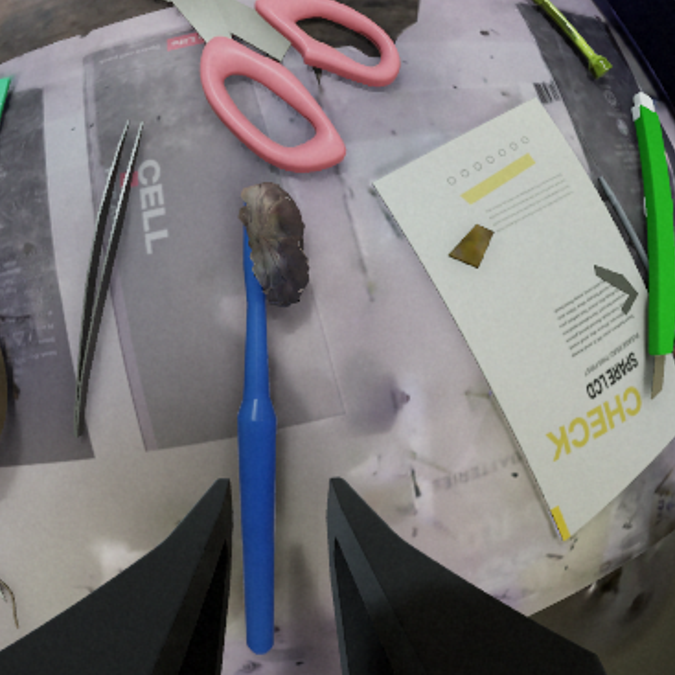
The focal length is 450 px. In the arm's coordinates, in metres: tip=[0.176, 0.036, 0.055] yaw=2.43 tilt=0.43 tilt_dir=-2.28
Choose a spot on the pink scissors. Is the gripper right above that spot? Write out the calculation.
Pink scissors: pixel (328, 146)
Going straight down, the gripper lands at: (277, 437)
Error right in the picture ≈ 0.020 m
Error up in the picture ≈ 0.115 m
Picture right, in the arm's axes = (cos(yaw), sin(yaw)) = (cos(2.43), sin(2.43)) = (-0.757, 0.653)
Picture up, in the arm's axes = (-sin(yaw), cos(yaw)) = (-0.653, -0.757)
Move = error right × picture right + error up × picture up = 0.020 × (-0.757, 0.653) + 0.115 × (-0.653, -0.757) = (-0.090, -0.074) m
Goal = tip + move = (0.176, 0.036) + (-0.090, -0.074) = (0.086, -0.038) m
Length of the move = √((-0.090)² + (-0.074)²) = 0.117 m
Lined up (within 0.02 m)? 0.117 ≥ 0.02, so no
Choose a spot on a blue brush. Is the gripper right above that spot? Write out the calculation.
Blue brush: pixel (262, 241)
Going straight down, the gripper lands at: (277, 437)
Error right in the picture ≈ -0.006 m
Error up in the picture ≈ 0.073 m
Picture right, in the arm's axes = (cos(yaw), sin(yaw)) = (cos(2.43), sin(2.43)) = (-0.757, 0.653)
Picture up, in the arm's axes = (-sin(yaw), cos(yaw)) = (-0.653, -0.757)
Move = error right × picture right + error up × picture up = -0.006 × (-0.757, 0.653) + 0.073 × (-0.653, -0.757) = (-0.043, -0.059) m
Goal = tip + move = (0.176, 0.036) + (-0.043, -0.059) = (0.133, -0.023) m
Length of the move = √((-0.043)² + (-0.059)²) = 0.073 m
Lined up (within 0.02 m)? 0.073 ≥ 0.02, so no
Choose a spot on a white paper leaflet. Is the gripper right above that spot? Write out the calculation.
White paper leaflet: pixel (582, 401)
Going straight down, the gripper lands at: (277, 437)
Error right in the picture ≈ 0.139 m
Error up in the picture ≈ 0.007 m
Picture right, in the arm's axes = (cos(yaw), sin(yaw)) = (cos(2.43), sin(2.43)) = (-0.757, 0.653)
Picture up, in the arm's axes = (-sin(yaw), cos(yaw)) = (-0.653, -0.757)
Move = error right × picture right + error up × picture up = 0.139 × (-0.757, 0.653) + 0.007 × (-0.653, -0.757) = (-0.110, 0.085) m
Goal = tip + move = (0.176, 0.036) + (-0.110, 0.085) = (0.066, 0.121) m
Length of the move = √((-0.110)² + 0.085²) = 0.139 m
Lined up (within 0.02 m)? 0.139 ≥ 0.02, so no
